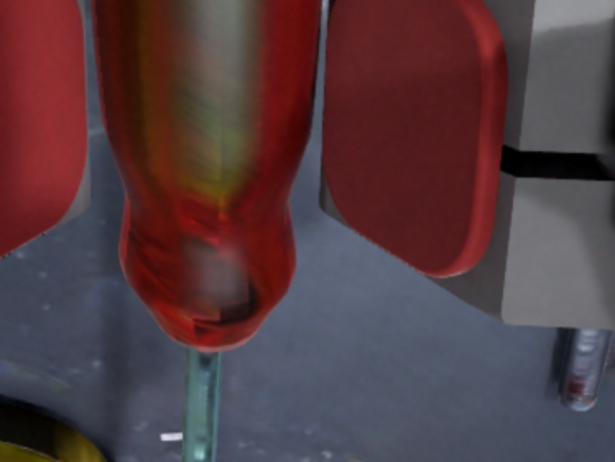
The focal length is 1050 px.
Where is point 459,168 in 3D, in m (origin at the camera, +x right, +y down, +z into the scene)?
(0.015, -0.006, 0.106)

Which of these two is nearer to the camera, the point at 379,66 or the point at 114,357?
the point at 379,66

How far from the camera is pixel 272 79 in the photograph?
123mm

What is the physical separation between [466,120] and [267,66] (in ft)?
0.091

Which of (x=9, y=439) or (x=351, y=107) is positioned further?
(x=9, y=439)

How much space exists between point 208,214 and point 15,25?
3.7 centimetres

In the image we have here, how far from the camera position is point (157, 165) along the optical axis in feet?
0.426

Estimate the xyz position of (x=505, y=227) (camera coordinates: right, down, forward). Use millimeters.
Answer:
(19, 0, 105)

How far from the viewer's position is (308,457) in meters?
0.289

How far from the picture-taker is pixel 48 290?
0.245 m

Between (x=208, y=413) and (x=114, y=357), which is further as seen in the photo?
(x=114, y=357)

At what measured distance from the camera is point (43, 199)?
120 mm

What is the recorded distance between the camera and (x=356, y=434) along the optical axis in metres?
0.284

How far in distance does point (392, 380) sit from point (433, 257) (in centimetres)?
16.3

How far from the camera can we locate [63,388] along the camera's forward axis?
26.7 cm

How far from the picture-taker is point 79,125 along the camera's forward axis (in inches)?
4.91
